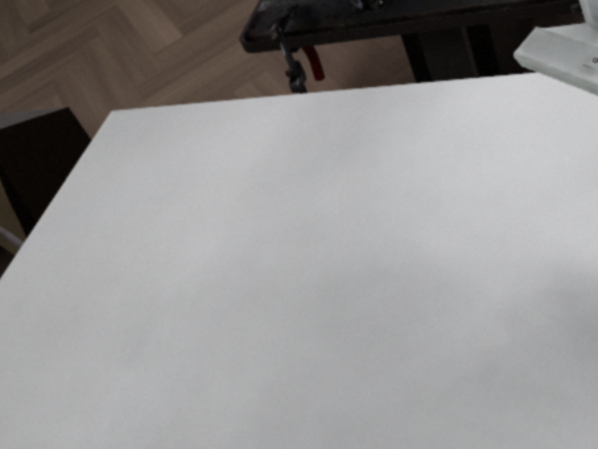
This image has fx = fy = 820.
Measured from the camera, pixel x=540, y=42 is 0.80 m away.
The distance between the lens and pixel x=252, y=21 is 1.50 m.
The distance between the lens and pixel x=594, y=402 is 0.85 m.
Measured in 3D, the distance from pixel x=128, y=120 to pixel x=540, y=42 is 0.94 m.
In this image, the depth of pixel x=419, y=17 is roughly 1.33 m.
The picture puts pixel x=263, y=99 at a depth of 1.44 m.
